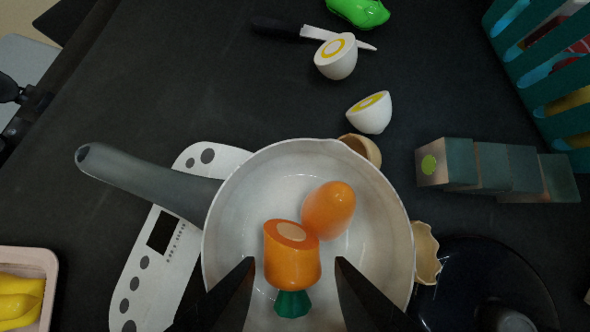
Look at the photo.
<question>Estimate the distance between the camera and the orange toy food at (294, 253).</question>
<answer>Approximately 9.6 centimeters</answer>
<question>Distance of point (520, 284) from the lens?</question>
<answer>Approximately 14.0 centimeters</answer>
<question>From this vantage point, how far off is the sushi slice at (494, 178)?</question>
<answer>Approximately 13.7 centimeters</answer>
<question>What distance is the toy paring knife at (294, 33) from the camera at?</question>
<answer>Approximately 19.4 centimeters</answer>
